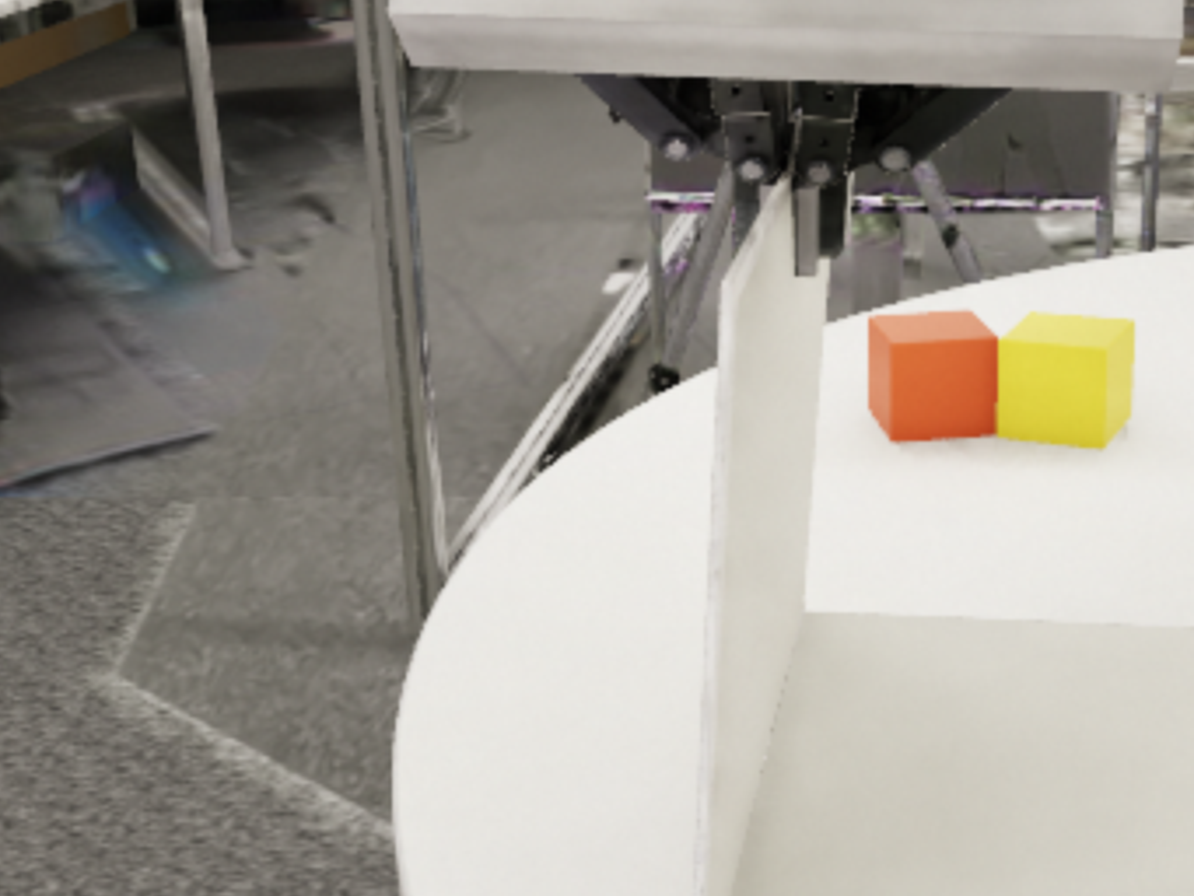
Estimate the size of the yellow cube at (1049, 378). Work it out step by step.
Physical span ≈ 6.6 cm
Edges: (998, 375), (1134, 385)
Apparent span = √((1134 - 998)² + (385 - 375)²) = 136 px
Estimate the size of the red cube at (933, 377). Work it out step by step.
Physical span ≈ 6.5 cm
Edges: (933, 311), (933, 441)
Apparent span = 441 - 311 = 130 px
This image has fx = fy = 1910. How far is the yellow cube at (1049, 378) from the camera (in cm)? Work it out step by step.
Depth = focal length × physical span / apparent span = 1910 × 6.6 / 136 = 92.7 cm
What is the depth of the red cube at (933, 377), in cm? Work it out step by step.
Depth = focal length × physical span / apparent span = 1910 × 6.5 / 130 = 95.5 cm
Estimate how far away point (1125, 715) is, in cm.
57.5
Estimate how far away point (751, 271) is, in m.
0.42
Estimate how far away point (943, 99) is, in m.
0.44
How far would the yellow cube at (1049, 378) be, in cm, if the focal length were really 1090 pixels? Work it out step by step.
Depth = focal length × physical span / apparent span = 1090 × 6.6 / 136 = 52.9 cm
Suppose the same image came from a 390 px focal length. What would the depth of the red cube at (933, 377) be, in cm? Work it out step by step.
Depth = focal length × physical span / apparent span = 390 × 6.5 / 130 = 19.5 cm
